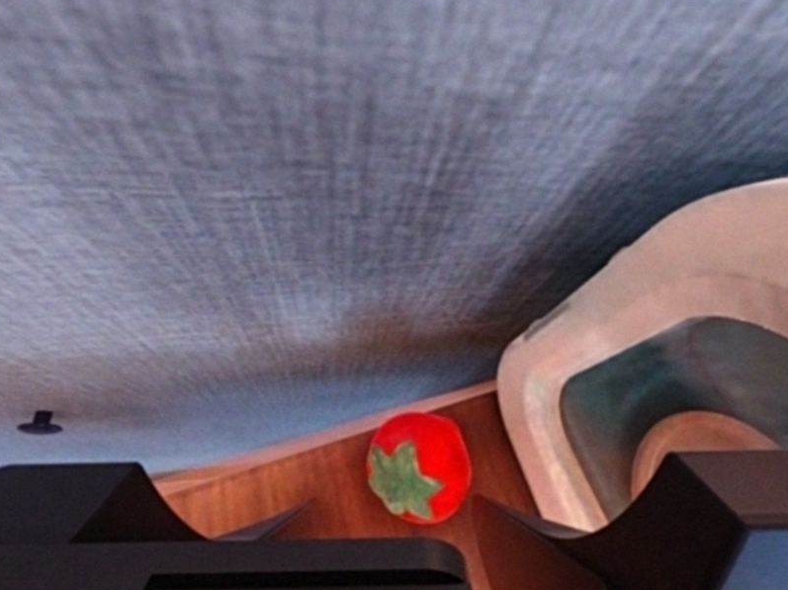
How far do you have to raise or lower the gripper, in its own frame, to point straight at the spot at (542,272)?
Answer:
Up 7.9 cm
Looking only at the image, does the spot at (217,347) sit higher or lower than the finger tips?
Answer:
Higher
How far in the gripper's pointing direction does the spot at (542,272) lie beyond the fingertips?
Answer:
4.9 cm
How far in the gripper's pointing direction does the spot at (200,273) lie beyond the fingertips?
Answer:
2.5 cm
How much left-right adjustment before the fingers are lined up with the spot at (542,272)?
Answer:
Right 6.3 cm
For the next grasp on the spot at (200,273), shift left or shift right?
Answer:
Left
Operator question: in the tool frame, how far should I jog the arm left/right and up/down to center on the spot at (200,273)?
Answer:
Left 7.1 cm, up 8.7 cm
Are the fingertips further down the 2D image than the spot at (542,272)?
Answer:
Yes
